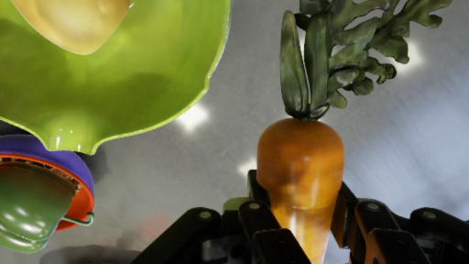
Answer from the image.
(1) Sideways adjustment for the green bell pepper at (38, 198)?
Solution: Left 21.1 centimetres
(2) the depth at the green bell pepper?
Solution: 31.1 centimetres
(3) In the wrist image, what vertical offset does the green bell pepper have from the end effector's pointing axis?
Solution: Down 7.2 centimetres
